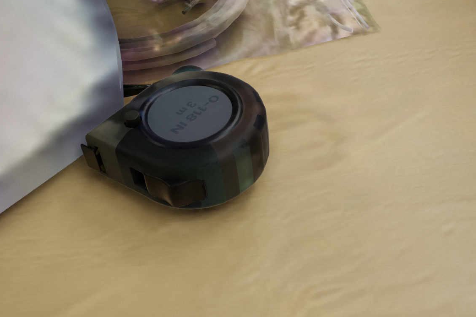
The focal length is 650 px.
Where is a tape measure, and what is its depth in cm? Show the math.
Location: (205, 139)
Endpoints: (126, 104), (261, 173)
Span in the image = √((261 - 126)² + (173 - 104)²) = 152 px
Real span ≈ 6.2 cm
Depth = focal length · real span / span in the image = 650 · 6.2 / 152 = 26.5 cm
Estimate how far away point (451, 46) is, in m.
0.332
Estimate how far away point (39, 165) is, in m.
0.271
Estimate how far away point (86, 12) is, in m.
0.336
